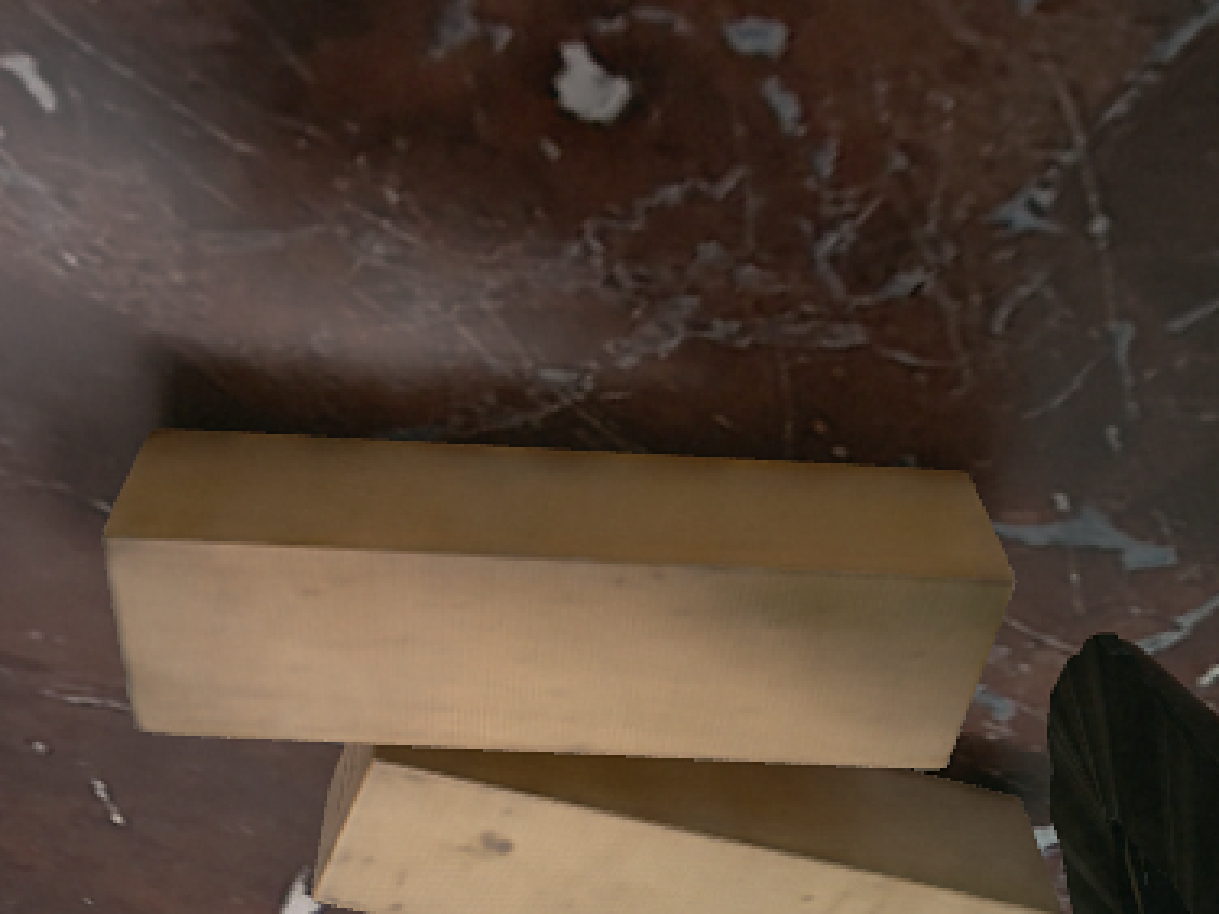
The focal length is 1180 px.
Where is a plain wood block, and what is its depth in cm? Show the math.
Position in the image: (299, 526)
Edge pixels: (107, 578), (1001, 625)
Apparent span = √((1001 - 107)² + (625 - 578)²) = 895 px
Physical span ≈ 7.5 cm
Depth = focal length × physical span / apparent span = 1180 × 7.5 / 895 = 9.9 cm
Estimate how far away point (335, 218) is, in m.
0.095
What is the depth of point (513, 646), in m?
0.101
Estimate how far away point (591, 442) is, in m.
0.107
